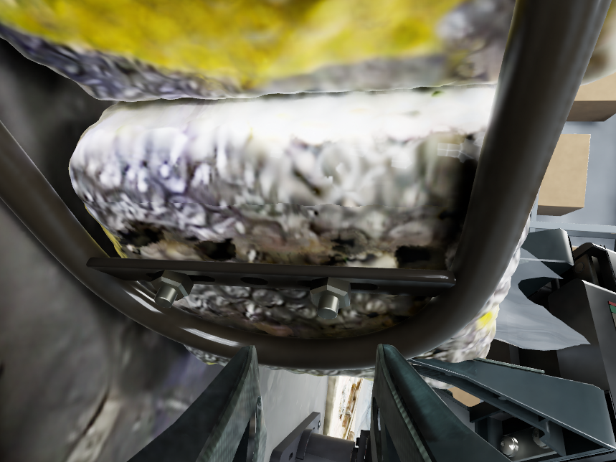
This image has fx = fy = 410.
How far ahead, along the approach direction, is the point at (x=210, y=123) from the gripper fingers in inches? 1.5
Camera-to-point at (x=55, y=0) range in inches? 3.2
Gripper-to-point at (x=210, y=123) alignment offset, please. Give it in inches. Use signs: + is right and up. (-1.1, +2.0)
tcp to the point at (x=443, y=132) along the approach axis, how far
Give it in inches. 0.8
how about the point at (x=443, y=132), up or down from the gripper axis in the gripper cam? up
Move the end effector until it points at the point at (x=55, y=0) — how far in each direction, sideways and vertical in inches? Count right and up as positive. (-2.1, +3.1)
